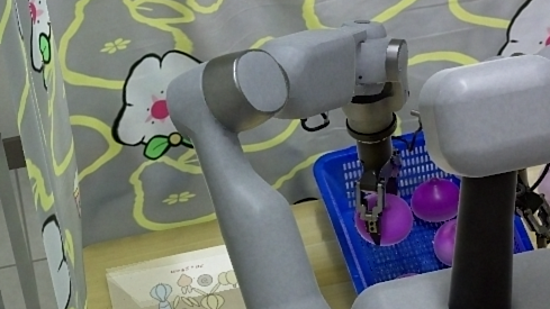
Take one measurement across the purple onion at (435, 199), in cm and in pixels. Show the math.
True size ≈ 6.6 cm
Endpoints: (435, 177), (435, 221)
Size in pixels = 221 - 177 = 44 px
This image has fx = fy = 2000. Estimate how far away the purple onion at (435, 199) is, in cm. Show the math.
Distance from the camera = focal length × true size / size in pixels = 2000 × 6.6 / 44 = 300.0 cm
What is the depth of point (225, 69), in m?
2.31
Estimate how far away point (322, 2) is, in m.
2.86
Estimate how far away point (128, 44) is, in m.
2.80
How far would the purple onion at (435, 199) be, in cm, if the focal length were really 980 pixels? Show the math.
Distance from the camera = focal length × true size / size in pixels = 980 × 6.6 / 44 = 147.0 cm
